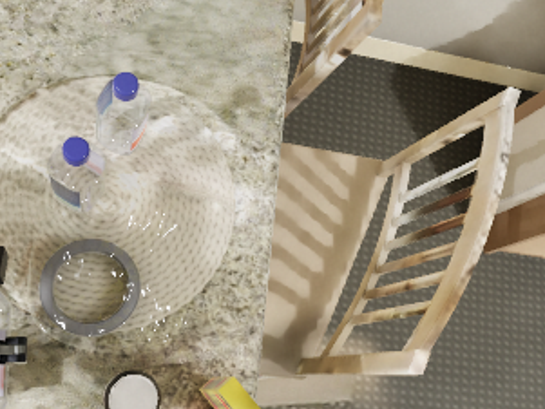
1. When you look at this picture and think about how far things are from the camera, which would you say is nearer, the seat at (305, 228) or the gray ring at (109, 297)?
the gray ring
2. How far back from the lens is point (270, 277)?
approx. 1.3m
3. Quick one: depth of point (382, 344)?
approx. 2.0m
